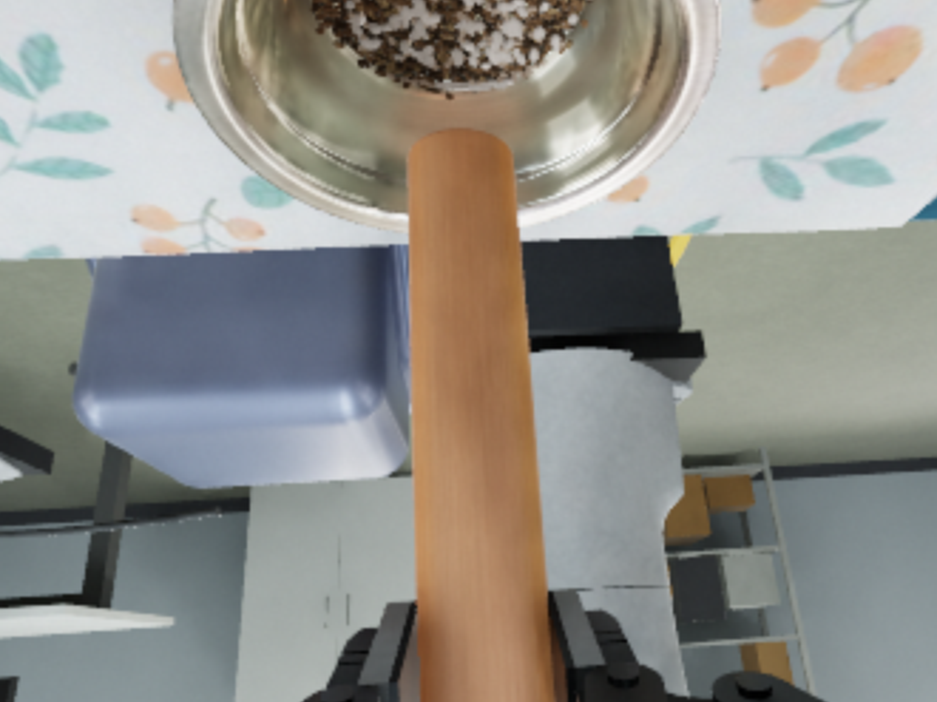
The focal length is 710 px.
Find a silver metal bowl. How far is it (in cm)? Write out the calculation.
Location: (254, 9)
Edges: (173, 19), (720, 19)
Apparent size = 720 - 173 = 547 px
True size ≈ 12.6 cm
Distance from the camera = focal length * true size / apparent size = 710 * 12.6 / 547 = 16.4 cm
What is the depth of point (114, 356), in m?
0.47
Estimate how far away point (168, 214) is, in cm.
29.8
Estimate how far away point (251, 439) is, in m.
0.50
